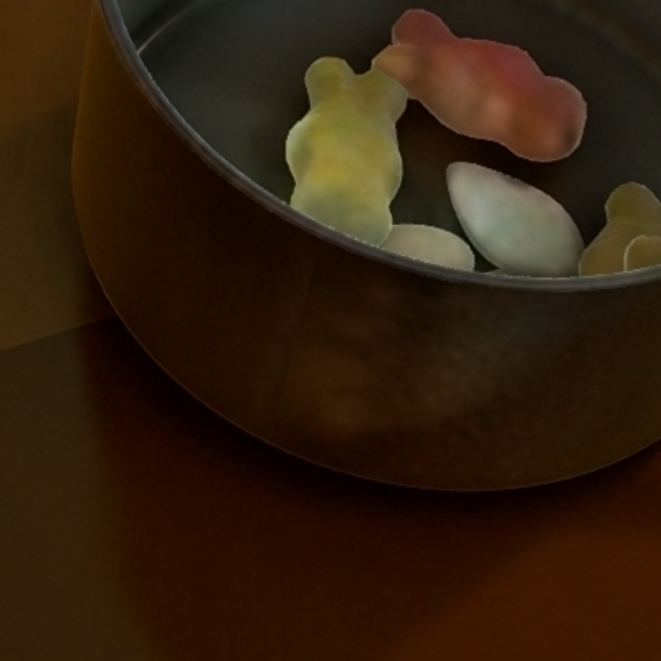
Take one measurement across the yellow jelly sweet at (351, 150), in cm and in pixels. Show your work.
Real size ≈ 1.3 cm
Opposite edges: (287, 137), (401, 161)
Apparent size = √((401 - 287)² + (161 - 137)²) = 116 px
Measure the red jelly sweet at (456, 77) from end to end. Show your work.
Real size ≈ 2.4 cm
Opposite edges: (385, 49), (583, 127)
Apparent size = √((583 - 385)² + (127 - 49)²) = 213 px
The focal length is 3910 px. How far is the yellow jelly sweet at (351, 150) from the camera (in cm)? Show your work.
Depth = focal length × real size / apparent size = 3910 × 1.3 / 116 = 43.8 cm
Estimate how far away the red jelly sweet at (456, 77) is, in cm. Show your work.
Depth = focal length × real size / apparent size = 3910 × 2.4 / 213 = 44.1 cm
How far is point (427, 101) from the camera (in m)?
0.45
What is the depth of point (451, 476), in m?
0.41
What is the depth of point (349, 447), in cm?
41.2
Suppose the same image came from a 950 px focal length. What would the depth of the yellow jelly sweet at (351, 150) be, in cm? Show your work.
Depth = focal length × real size / apparent size = 950 × 1.3 / 116 = 10.6 cm
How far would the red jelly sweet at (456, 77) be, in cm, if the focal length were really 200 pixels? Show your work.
Depth = focal length × real size / apparent size = 200 × 2.4 / 213 = 2.3 cm
